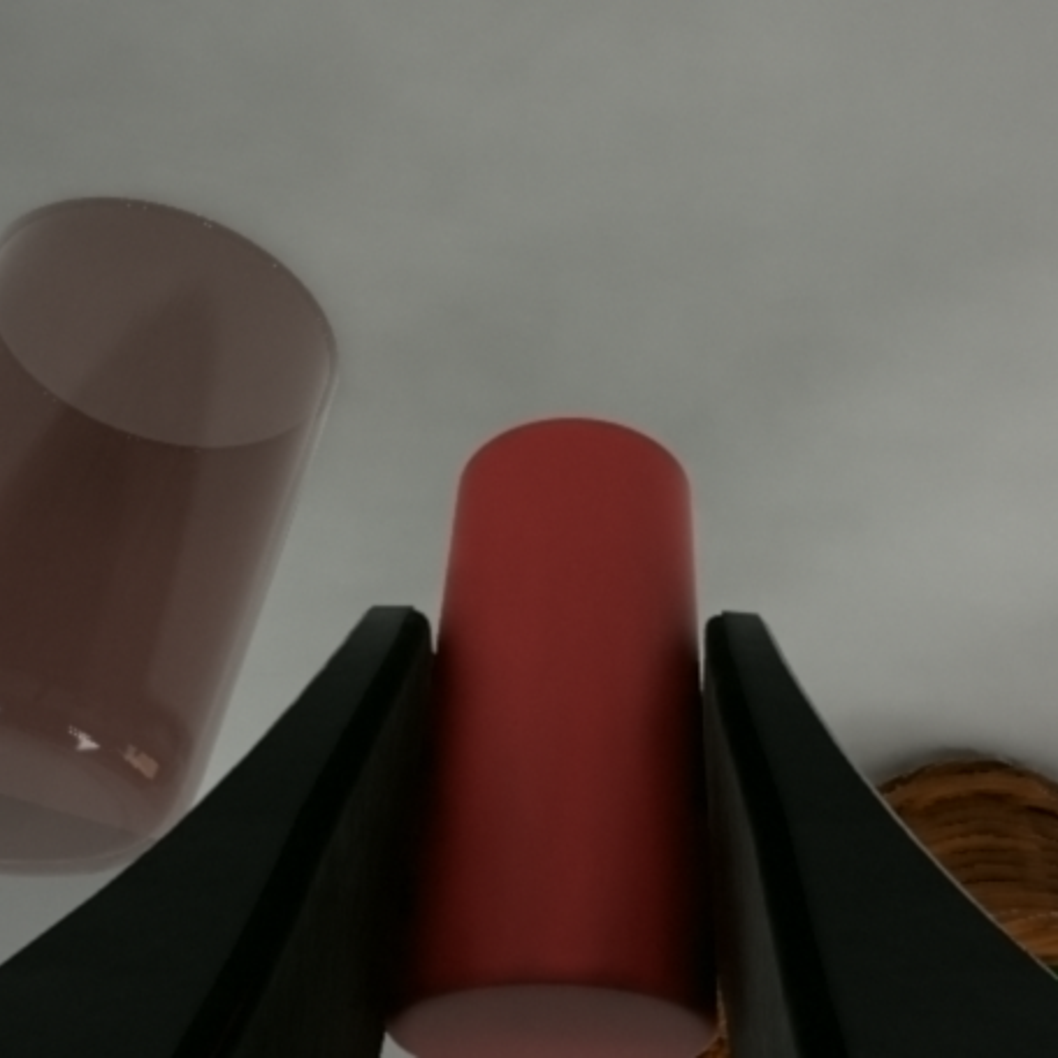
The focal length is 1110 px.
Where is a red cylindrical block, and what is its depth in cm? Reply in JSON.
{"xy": [495, 945], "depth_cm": 8.4}
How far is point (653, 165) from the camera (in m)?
0.18
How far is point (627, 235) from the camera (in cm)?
19.6
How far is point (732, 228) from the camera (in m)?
0.19
